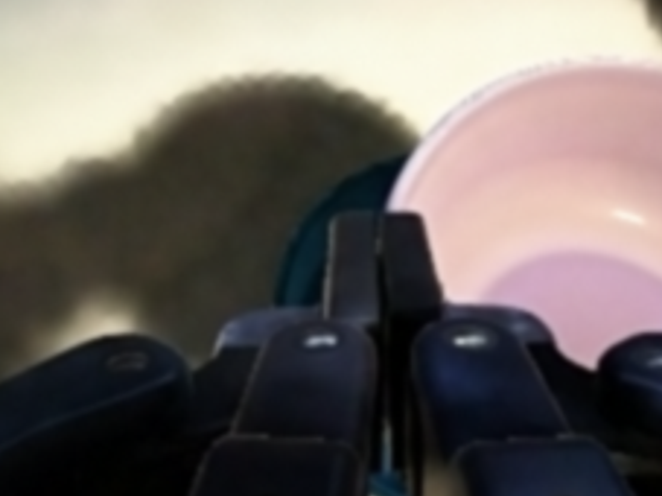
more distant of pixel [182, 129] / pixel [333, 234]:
Pixel [182, 129]
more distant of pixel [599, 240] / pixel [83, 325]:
Pixel [83, 325]
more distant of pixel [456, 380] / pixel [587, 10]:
Pixel [587, 10]
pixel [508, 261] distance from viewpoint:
0.176m
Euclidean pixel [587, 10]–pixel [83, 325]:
0.257m
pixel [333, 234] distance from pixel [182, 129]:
0.196m
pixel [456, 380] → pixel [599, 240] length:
0.114m
